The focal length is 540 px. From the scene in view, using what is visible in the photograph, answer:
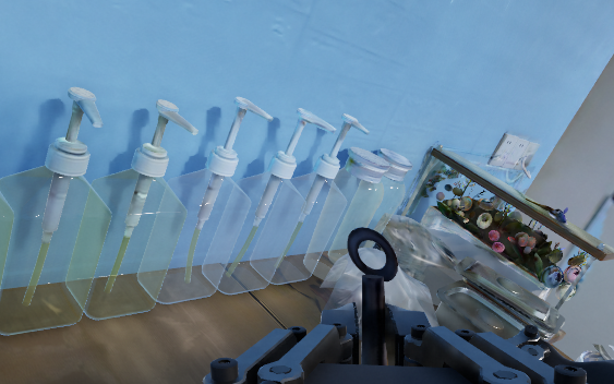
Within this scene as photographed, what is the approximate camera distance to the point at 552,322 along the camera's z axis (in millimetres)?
898

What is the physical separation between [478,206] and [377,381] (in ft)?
3.489

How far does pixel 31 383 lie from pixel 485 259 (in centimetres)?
86.6

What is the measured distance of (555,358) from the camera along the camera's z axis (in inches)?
10.53

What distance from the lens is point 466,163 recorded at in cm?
115.4

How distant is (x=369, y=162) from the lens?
35.24 inches

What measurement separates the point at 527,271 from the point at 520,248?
5.2 centimetres

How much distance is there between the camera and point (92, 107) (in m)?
0.510

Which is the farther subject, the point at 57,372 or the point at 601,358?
the point at 601,358

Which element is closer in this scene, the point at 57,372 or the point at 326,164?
the point at 57,372

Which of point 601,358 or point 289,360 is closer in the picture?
point 289,360

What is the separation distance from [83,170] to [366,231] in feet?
1.395

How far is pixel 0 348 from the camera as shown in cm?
54.4

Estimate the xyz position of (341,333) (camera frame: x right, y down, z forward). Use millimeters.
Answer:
(11, 44, 165)

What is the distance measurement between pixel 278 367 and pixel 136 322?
58.9 centimetres

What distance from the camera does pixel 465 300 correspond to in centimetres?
90.0

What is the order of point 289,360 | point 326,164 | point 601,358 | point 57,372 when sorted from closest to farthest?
point 289,360
point 57,372
point 326,164
point 601,358

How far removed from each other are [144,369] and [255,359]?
0.522 metres

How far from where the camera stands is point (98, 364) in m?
0.576

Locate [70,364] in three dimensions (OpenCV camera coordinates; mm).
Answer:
(-253, 185, 561)

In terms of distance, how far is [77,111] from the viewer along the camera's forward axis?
52.6 centimetres

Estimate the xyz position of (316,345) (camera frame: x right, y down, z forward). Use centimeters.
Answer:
(0.3, 4.1, 14.1)

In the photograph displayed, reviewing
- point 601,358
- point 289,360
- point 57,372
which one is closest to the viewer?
point 289,360
